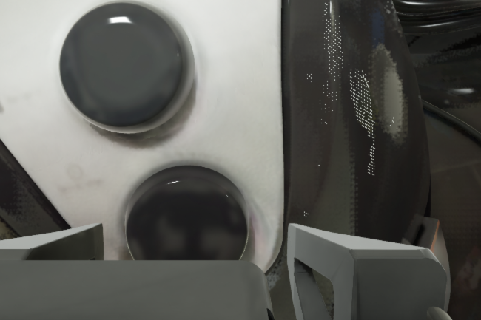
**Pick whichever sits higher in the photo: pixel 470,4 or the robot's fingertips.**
pixel 470,4

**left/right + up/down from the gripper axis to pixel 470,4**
0.234 meters to the right / 0.055 meters up

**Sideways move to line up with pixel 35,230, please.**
0.062 meters to the left

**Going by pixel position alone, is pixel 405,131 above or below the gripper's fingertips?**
above

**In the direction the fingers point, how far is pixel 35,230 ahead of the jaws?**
0.020 meters

